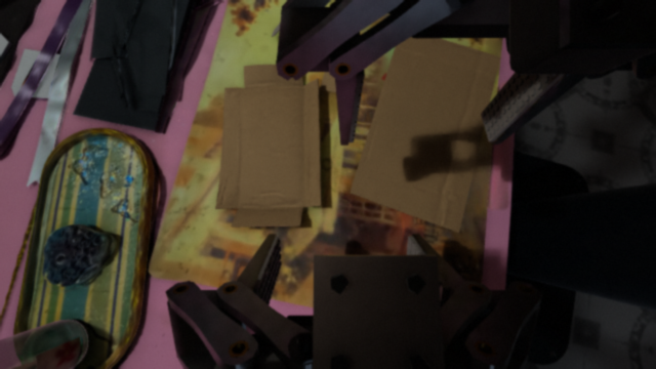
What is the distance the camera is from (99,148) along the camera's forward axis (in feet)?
0.918

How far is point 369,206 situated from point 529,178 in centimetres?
69.0

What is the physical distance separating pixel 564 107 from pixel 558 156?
0.209m

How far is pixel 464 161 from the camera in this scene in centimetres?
27.7

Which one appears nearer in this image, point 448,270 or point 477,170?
point 448,270

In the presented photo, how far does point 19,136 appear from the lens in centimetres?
28.7

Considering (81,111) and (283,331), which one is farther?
(81,111)

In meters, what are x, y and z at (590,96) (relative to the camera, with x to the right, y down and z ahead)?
(1.052, -0.351, 1.044)

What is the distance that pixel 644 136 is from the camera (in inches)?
39.97

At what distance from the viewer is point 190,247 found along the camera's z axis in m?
0.264

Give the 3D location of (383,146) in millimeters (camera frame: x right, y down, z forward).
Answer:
(60, -41, 280)

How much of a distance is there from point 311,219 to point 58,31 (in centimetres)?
36.9

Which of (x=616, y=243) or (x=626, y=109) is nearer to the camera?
(x=616, y=243)

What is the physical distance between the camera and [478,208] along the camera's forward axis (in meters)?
0.270

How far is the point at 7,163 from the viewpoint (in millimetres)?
282

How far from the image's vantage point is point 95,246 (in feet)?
0.812

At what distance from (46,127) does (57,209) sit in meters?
0.094
